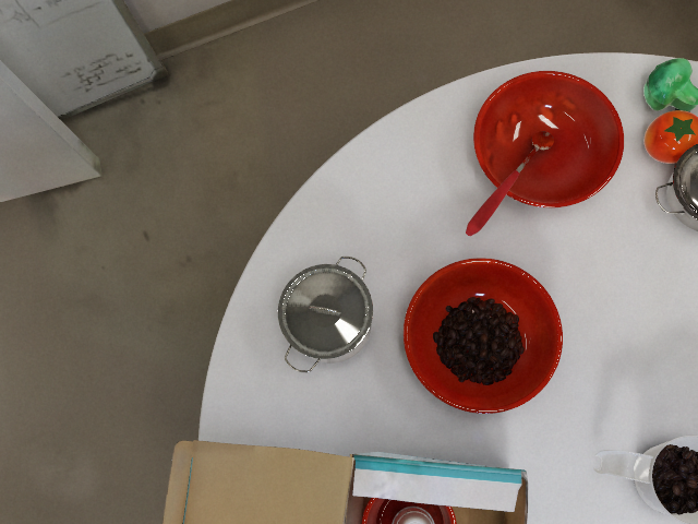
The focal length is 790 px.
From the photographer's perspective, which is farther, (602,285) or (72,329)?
(72,329)

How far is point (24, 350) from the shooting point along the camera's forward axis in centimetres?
167.0

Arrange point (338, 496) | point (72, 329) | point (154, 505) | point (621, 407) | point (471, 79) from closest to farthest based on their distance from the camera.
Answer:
point (338, 496) < point (621, 407) < point (471, 79) < point (154, 505) < point (72, 329)

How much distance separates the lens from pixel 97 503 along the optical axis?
157.6 centimetres

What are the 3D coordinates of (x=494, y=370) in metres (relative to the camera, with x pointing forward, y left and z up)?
(0.845, -0.156, -0.116)

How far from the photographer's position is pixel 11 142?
1.520 m

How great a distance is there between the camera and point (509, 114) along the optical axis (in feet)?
2.987

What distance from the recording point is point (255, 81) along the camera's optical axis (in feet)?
5.867

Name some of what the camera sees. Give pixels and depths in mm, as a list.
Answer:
- steel pot lid (310,323): 816 mm
- red bowl (541,322): 835 mm
- red-orange toy vegetable (658,142): 872 mm
- red spoon (482,218): 805 mm
- green toy vegetable (665,91): 881 mm

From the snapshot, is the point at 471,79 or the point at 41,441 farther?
the point at 41,441

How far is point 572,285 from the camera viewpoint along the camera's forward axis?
87.4cm

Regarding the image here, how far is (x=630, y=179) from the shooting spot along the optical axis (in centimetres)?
89.9

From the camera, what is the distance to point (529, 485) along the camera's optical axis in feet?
2.706

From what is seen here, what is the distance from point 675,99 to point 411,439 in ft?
1.588

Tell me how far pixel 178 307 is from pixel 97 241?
0.786ft

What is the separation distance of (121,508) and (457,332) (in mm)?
1004

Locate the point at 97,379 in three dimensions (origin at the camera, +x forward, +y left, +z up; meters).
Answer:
(1.641, 0.523, -0.244)

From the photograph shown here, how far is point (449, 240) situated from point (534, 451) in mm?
248
